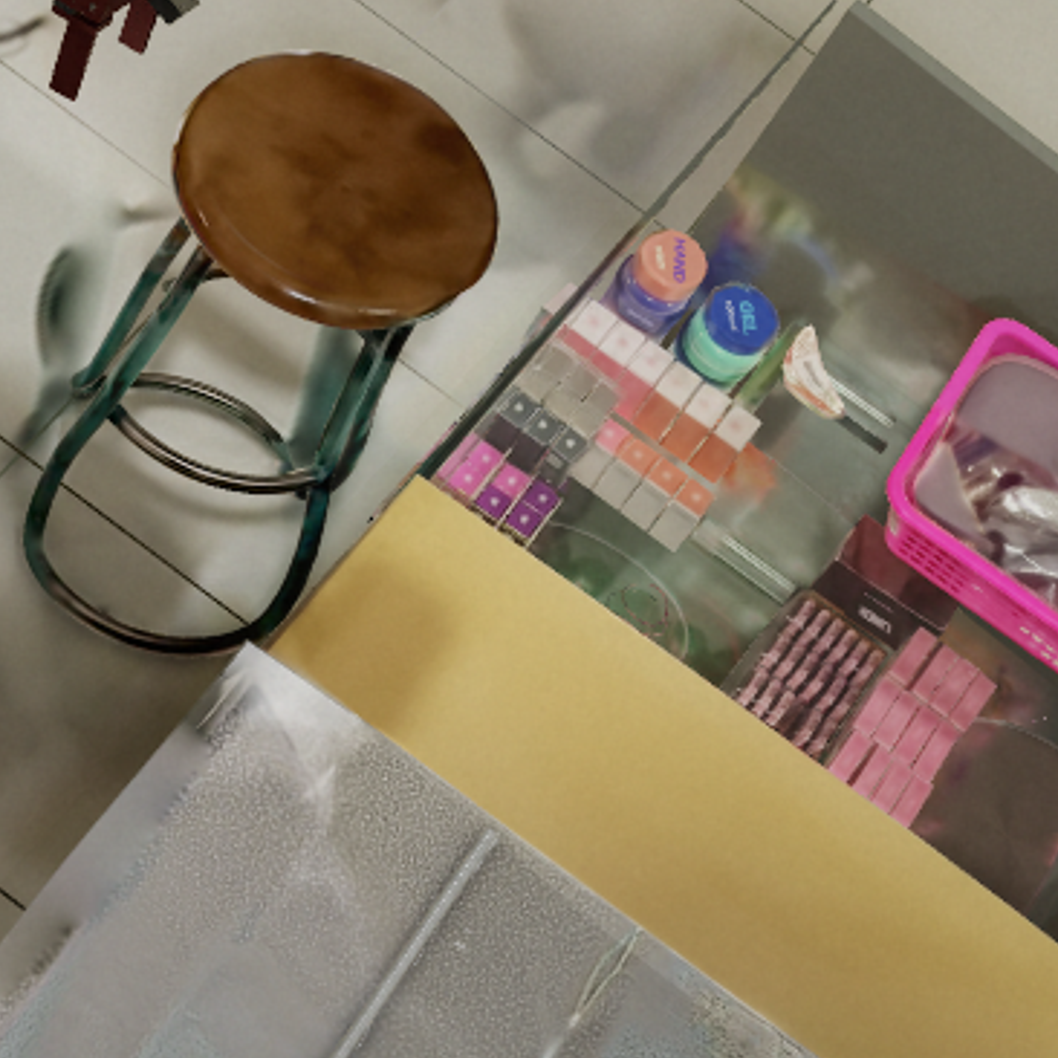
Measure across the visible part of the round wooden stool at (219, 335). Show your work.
True span ≈ 26.1 cm
Edges: (136, 283), (369, 430)
Span in the image = √((369 − 136)² + (430 − 283)²) = 275 px
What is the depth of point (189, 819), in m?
2.07
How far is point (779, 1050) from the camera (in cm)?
213.9
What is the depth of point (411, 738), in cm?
217.1
